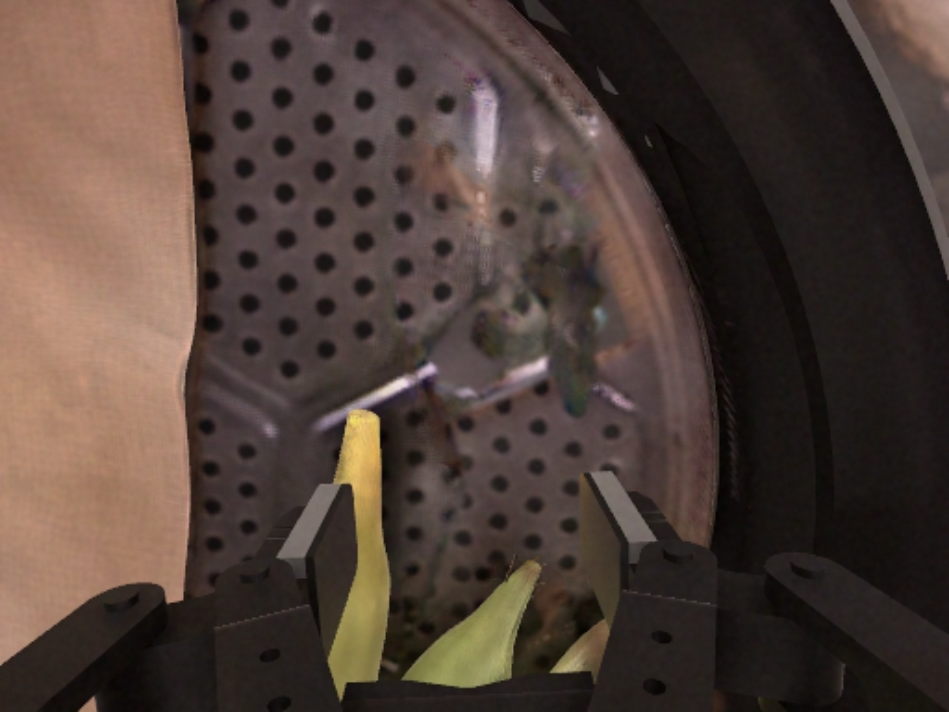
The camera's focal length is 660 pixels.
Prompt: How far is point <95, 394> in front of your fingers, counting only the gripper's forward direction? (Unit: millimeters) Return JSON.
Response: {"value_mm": 114}

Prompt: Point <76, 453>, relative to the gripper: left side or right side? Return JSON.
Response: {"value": "left"}

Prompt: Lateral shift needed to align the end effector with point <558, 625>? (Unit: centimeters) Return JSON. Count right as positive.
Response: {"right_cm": 4.0}

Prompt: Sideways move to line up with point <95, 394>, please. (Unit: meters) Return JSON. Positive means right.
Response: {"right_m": -0.145}

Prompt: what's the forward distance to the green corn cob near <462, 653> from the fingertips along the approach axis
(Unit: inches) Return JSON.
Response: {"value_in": 3.2}

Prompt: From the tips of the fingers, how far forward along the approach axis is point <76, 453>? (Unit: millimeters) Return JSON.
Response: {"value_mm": 114}

